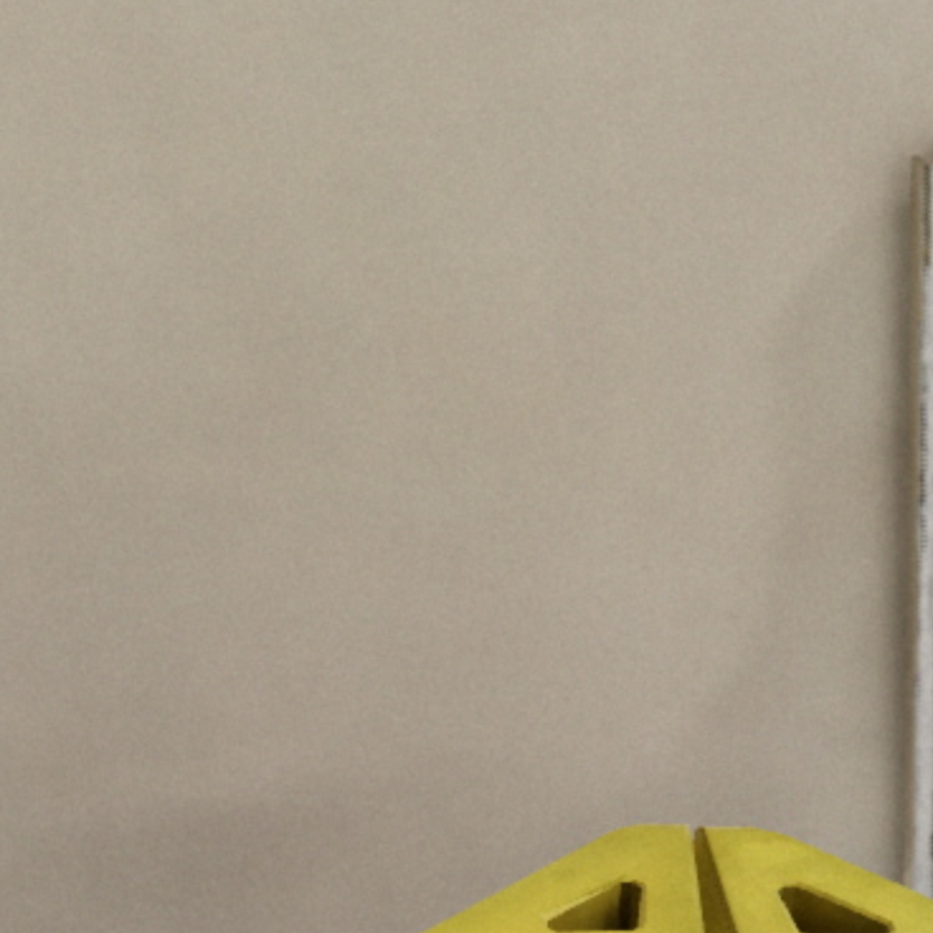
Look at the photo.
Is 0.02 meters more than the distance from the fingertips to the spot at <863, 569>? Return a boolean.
False

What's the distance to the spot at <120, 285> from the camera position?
0.136 meters

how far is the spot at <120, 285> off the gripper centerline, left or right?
Left 0.038 meters

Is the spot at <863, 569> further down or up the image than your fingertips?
Up

